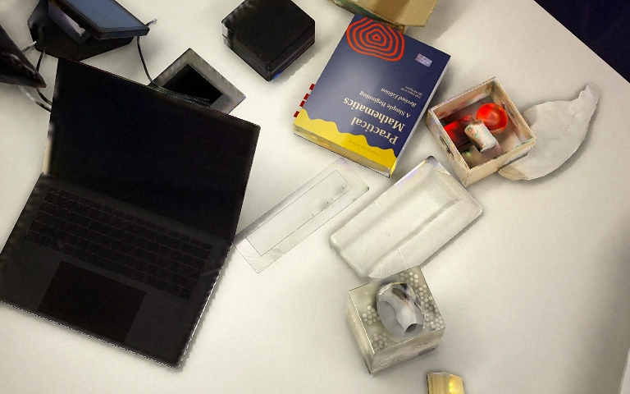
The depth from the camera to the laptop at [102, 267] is 2.05 m.
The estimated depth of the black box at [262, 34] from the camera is 2.15 m.
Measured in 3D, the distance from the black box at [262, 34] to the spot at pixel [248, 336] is 0.52 m.
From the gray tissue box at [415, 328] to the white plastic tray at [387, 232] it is 0.20 m.
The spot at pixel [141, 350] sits 2.00 m from the camera.
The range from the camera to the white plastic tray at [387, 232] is 2.07 m.
